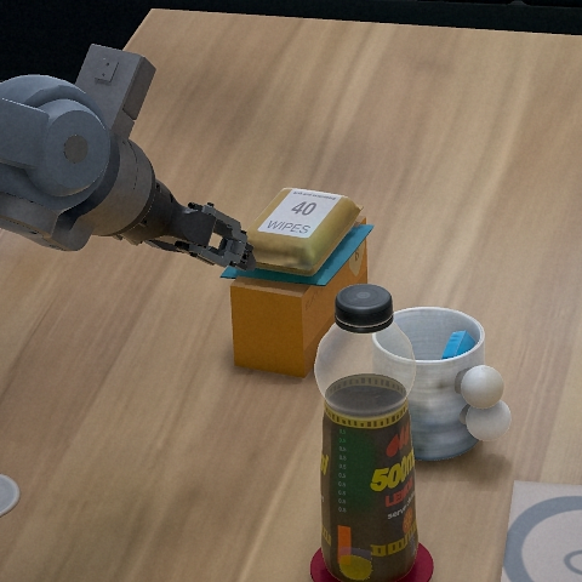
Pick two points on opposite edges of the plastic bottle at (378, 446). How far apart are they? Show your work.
Physical size ≈ 6.5 cm
Opposite edges: (322, 447), (412, 446)
Size in pixels = √((412 - 322)² + (447 - 446)²) = 90 px
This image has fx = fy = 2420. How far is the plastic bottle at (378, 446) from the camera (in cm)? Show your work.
Distance from the camera = focal length × physical size / size in pixels = 2420 × 6.5 / 90 = 174.8 cm
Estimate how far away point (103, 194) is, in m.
1.67
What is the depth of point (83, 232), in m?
1.68
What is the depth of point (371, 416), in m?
1.71
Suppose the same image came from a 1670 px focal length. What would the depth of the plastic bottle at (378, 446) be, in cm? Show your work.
Distance from the camera = focal length × physical size / size in pixels = 1670 × 6.5 / 90 = 120.6 cm
